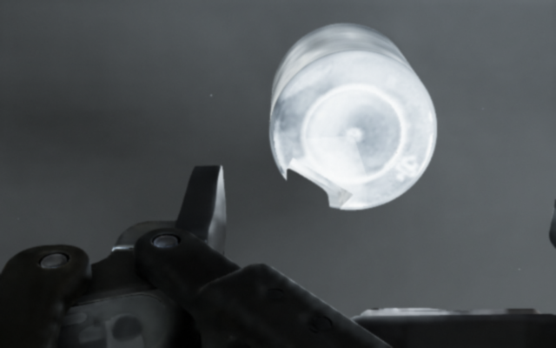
How far does the hand have to reach forward to get level with the translucent lid?
Answer: 4.3 centimeters
Is the gap between the fingertips and pixel [29, 188] smaller than 24 centimeters?
Answer: yes
Tell me the distance between the camera and pixel [45, 21].
Answer: 24.9 centimeters
Should the jaws be shifted right to match up with pixel [45, 21]?
Answer: no
left or right for pixel [39, 162]
Answer: left
How far above or below the gripper's pointing line is the translucent lid in the wrist camera image?
Answer: 0.1 centimeters up
